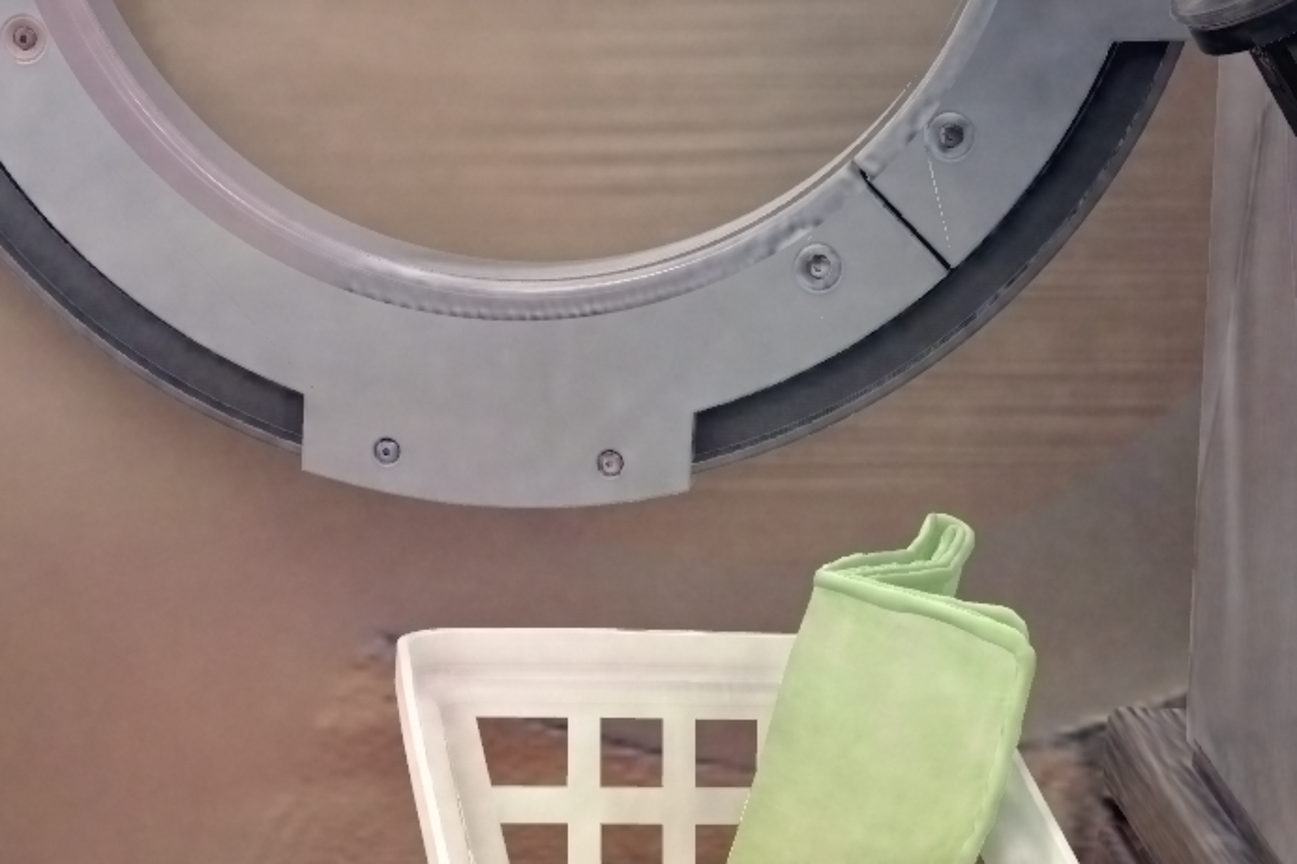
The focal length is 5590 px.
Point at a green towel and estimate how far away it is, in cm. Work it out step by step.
Location: (885, 656)
Edges: (780, 688), (1012, 760)
Apparent span = √((1012 - 780)² + (760 - 688)²) = 243 px
True span ≈ 3.8 cm
Distance = focal length × true span / apparent span = 5590 × 3.8 / 243 = 87.4 cm
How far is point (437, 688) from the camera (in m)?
0.978
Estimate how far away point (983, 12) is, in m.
0.939
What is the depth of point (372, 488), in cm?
98.2
